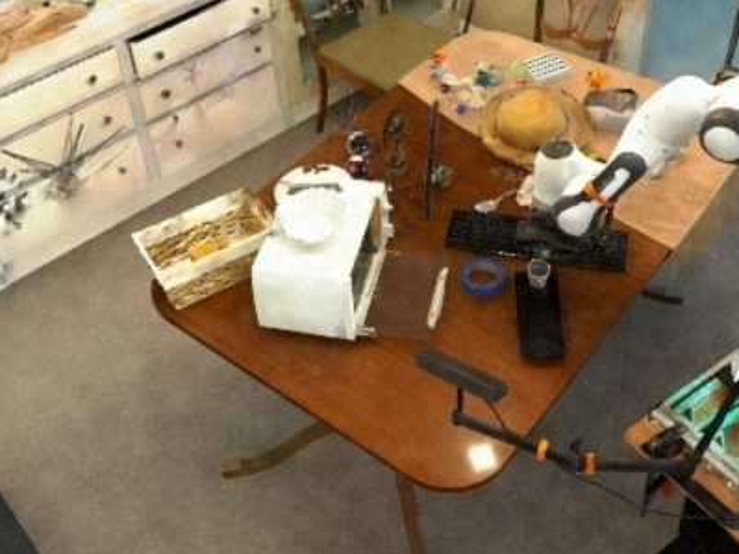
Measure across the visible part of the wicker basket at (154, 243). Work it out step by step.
Real size ≈ 21.2 cm
Edges: (194, 209), (229, 284)
Apparent size = sqrt((229 - 194)^2 + (284 - 209)^2) = 83 px
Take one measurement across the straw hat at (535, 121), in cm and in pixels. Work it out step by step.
Real size ≈ 30.7 cm
Edges: (481, 138), (583, 107)
Apparent size = sqrt((583 - 481)^2 + (138 - 107)^2) = 107 px
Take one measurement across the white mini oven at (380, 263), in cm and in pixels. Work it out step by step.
Real size ≈ 45.5 cm
Edges: (263, 246), (445, 273)
Apparent size = sqrt((445 - 263)^2 + (273 - 246)^2) = 184 px
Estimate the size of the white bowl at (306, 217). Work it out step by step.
Real size ≈ 16.1 cm
Edges: (282, 229), (344, 198)
Apparent size = sqrt((344 - 282)^2 + (229 - 198)^2) = 69 px
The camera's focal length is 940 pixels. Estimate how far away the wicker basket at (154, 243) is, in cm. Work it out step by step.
Depth = focal length * real size / apparent size = 940 * 21.2 / 83 = 240.1 cm
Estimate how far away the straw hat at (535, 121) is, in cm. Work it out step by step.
Depth = focal length * real size / apparent size = 940 * 30.7 / 107 = 269.7 cm
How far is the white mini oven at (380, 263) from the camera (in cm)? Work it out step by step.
Depth = focal length * real size / apparent size = 940 * 45.5 / 184 = 232.4 cm
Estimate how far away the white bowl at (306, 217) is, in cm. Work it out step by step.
Depth = focal length * real size / apparent size = 940 * 16.1 / 69 = 219.3 cm
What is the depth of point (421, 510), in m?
2.654
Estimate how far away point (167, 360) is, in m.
3.165
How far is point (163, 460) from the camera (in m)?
2.854
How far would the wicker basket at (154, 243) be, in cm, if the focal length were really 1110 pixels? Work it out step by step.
Depth = focal length * real size / apparent size = 1110 * 21.2 / 83 = 283.5 cm
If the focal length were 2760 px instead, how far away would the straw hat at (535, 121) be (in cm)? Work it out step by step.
Depth = focal length * real size / apparent size = 2760 * 30.7 / 107 = 791.9 cm
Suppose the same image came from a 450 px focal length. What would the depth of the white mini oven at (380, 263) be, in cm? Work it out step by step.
Depth = focal length * real size / apparent size = 450 * 45.5 / 184 = 111.3 cm
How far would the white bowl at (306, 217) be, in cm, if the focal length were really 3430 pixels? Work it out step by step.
Depth = focal length * real size / apparent size = 3430 * 16.1 / 69 = 800.3 cm
